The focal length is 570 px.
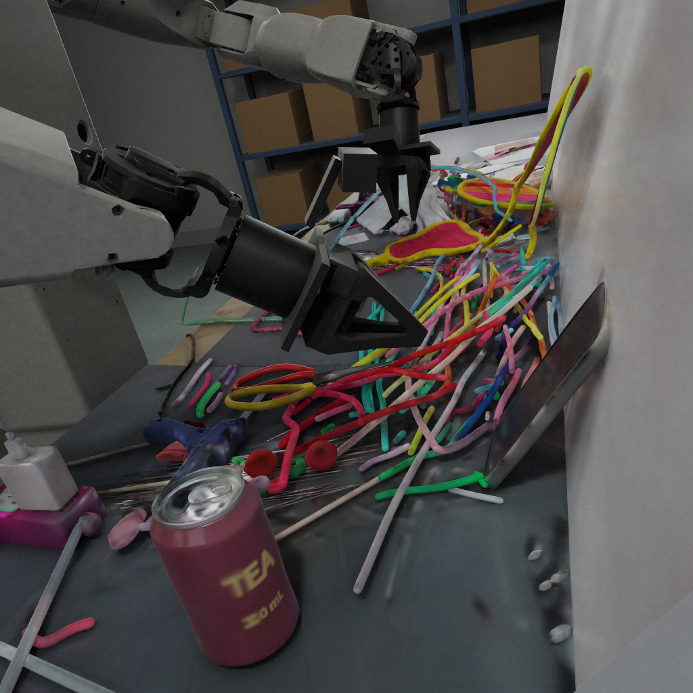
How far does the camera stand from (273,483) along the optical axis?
47.9cm

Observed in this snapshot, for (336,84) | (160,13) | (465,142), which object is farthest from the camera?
(465,142)

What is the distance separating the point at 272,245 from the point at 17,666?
0.326 metres

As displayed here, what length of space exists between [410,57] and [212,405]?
0.538 meters

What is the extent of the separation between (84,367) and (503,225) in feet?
2.218

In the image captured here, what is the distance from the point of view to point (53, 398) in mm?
807

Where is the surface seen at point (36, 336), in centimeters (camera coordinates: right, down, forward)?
(-41.6, -1.3, 76.0)

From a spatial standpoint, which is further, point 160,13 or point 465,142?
point 465,142

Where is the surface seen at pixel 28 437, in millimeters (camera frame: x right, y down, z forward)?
(-487, 139, 865)

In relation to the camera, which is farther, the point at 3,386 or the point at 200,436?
the point at 3,386

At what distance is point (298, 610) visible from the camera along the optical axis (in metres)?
0.373

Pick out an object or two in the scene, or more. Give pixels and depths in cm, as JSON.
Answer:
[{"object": "white charger plug", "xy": [28, 484], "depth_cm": 46.6}, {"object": "red can", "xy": [193, 544], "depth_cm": 30.5}, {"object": "black rectangular slab", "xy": [537, 392], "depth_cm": 41.7}]

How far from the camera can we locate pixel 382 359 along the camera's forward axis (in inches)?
26.76

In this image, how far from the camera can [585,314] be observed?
391 millimetres

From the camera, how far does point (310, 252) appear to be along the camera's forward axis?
392mm

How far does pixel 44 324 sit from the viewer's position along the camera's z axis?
75.2 centimetres

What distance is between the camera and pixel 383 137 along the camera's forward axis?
0.728 meters

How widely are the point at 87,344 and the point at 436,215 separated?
0.662m
